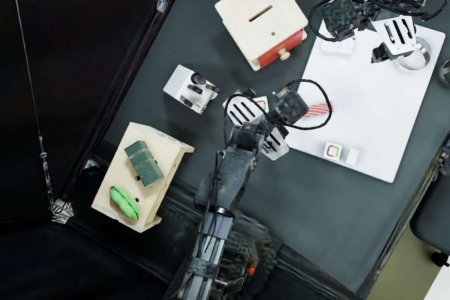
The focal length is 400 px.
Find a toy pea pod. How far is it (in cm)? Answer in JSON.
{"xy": [129, 212], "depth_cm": 84.6}
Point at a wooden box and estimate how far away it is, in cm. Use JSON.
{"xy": [256, 25], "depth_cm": 86.9}
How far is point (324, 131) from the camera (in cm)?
94.6
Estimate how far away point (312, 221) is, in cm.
95.1
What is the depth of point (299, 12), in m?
0.858
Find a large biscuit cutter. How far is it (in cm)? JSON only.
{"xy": [426, 51], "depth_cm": 84.6}
